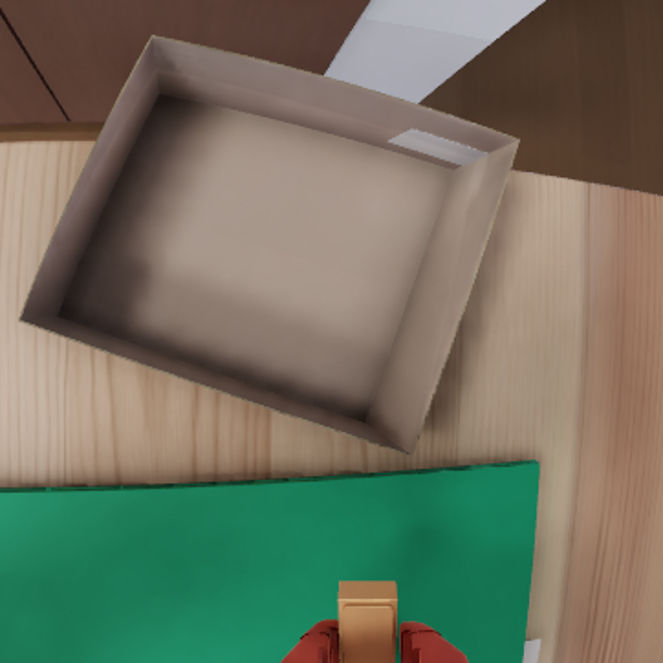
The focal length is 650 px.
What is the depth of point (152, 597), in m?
0.231
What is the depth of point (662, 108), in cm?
112.2
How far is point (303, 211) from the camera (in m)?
0.237
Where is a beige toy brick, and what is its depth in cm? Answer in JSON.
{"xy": [367, 632], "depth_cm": 16.5}
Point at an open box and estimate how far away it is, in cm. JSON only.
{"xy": [348, 312], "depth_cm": 24.6}
